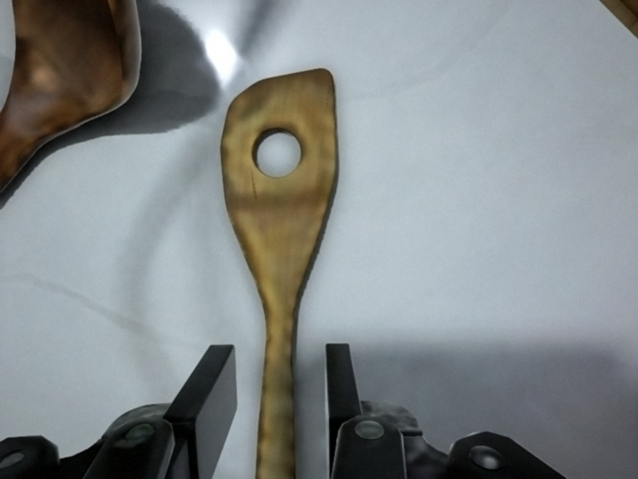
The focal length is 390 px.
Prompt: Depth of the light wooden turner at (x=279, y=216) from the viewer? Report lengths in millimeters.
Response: The camera is 195 mm from the light wooden turner at (x=279, y=216).

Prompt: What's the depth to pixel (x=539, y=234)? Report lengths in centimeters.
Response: Somewhere near 20.1 cm.

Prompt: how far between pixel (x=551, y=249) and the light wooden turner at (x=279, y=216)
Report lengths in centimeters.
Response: I get 14.2 cm.

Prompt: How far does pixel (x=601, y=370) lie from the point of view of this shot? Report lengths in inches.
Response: Its depth is about 8.2 in.

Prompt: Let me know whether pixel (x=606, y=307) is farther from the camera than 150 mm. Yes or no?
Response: Yes

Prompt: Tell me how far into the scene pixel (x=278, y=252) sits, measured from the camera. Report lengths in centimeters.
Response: About 19.7 cm.

